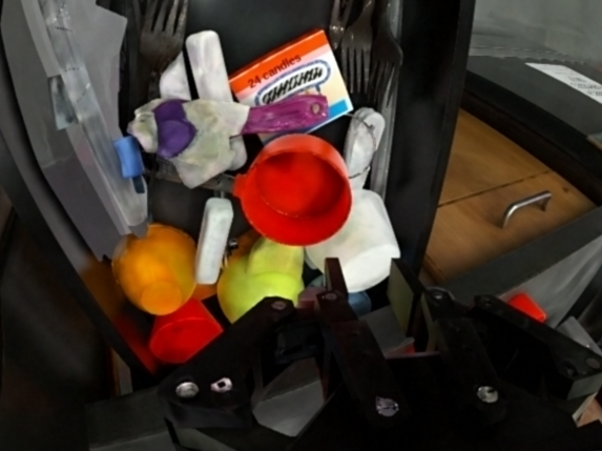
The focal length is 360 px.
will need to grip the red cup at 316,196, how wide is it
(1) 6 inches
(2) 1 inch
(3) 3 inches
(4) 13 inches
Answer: 3
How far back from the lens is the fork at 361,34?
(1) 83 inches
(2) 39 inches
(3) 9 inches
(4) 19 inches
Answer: 3
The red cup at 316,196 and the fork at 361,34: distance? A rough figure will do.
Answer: 5 inches.
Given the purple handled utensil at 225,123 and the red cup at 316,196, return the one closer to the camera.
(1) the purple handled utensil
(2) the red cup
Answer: 1
